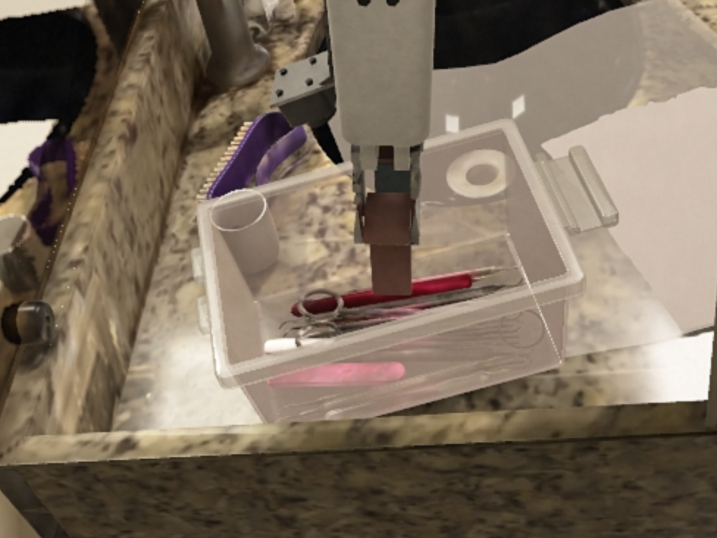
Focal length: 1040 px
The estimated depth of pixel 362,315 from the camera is 61.7 cm.
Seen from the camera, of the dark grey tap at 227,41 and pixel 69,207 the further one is the dark grey tap at 227,41.
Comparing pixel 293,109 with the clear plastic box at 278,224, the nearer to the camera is pixel 293,109.
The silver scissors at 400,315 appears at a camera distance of 61.4 cm.
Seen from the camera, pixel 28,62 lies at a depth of 57.4 cm.
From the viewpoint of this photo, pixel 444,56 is 96.0 cm away.
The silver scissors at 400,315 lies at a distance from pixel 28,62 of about 25.5 cm.
